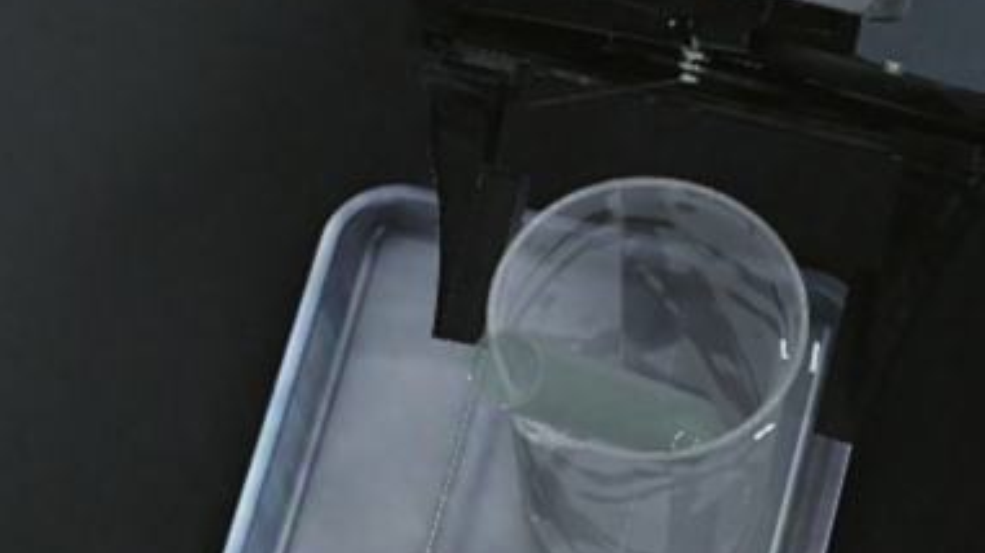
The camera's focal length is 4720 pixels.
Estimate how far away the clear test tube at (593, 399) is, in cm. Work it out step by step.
Actual size ≈ 1.8 cm
Opposite edges: (581, 433), (607, 362)
Size in pixels = √((607 − 581)² + (433 − 362)²) = 76 px
Depth = focal length × actual size / size in pixels = 4720 × 1.8 / 76 = 111.8 cm
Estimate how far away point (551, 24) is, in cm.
120.2
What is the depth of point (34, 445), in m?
1.256
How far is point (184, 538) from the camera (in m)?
1.241
